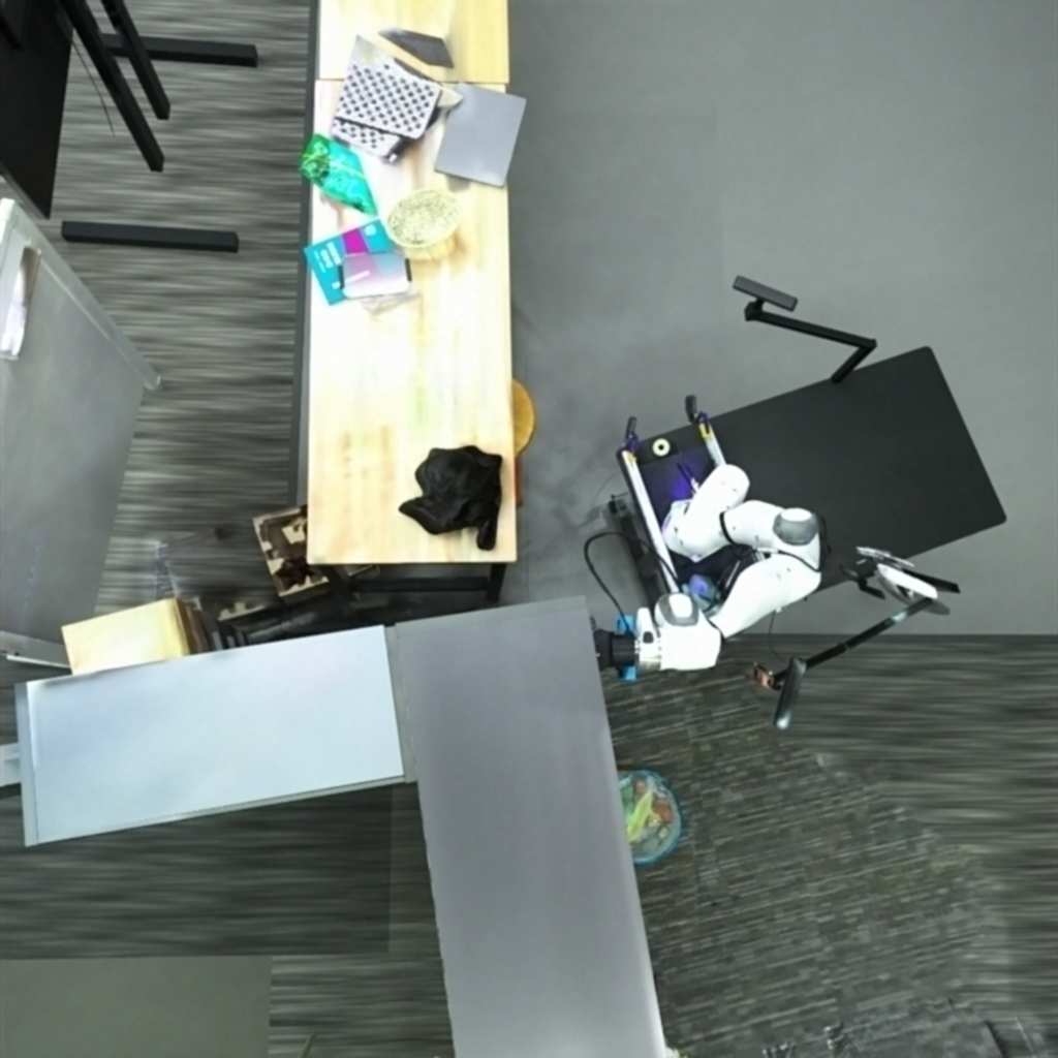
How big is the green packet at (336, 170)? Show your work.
True size ~ 23.0 cm
Edge pixels: (304, 152), (370, 190)
Apparent size = sqrt((370 - 304)**2 + (190 - 152)**2) = 76 px
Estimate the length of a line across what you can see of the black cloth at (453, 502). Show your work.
True size ~ 27.6 cm
Edge pixels: (444, 533), (471, 445)
Apparent size = sqrt((471 - 444)**2 + (533 - 445)**2) = 92 px
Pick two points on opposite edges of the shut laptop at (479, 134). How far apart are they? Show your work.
True size ~ 22.2 cm
Edge pixels: (445, 125), (515, 144)
Apparent size = sqrt((515 - 445)**2 + (144 - 125)**2) = 73 px
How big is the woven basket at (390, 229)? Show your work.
True size ~ 23.8 cm
Edge pixels: (388, 235), (458, 200)
Apparent size = sqrt((458 - 388)**2 + (235 - 200)**2) = 78 px
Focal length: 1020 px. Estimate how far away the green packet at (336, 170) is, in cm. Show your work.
Depth = focal length * true size / apparent size = 1020 * 23.0 / 76 = 308.7 cm
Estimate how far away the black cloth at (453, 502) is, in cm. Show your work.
Depth = focal length * true size / apparent size = 1020 * 27.6 / 92 = 306.0 cm
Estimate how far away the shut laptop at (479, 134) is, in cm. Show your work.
Depth = focal length * true size / apparent size = 1020 * 22.2 / 73 = 310.2 cm
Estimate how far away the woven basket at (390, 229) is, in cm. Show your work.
Depth = focal length * true size / apparent size = 1020 * 23.8 / 78 = 311.2 cm
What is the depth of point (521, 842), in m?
1.908
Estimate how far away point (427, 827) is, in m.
1.902
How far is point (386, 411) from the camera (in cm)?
296.0
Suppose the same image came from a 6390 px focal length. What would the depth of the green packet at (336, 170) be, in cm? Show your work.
Depth = focal length * true size / apparent size = 6390 * 23.0 / 76 = 1933.8 cm
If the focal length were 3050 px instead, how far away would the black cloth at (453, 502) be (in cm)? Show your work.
Depth = focal length * true size / apparent size = 3050 * 27.6 / 92 = 915.0 cm
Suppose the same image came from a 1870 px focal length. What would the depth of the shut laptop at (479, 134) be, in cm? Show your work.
Depth = focal length * true size / apparent size = 1870 * 22.2 / 73 = 568.7 cm
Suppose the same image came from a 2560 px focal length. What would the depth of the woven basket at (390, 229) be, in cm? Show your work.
Depth = focal length * true size / apparent size = 2560 * 23.8 / 78 = 781.1 cm
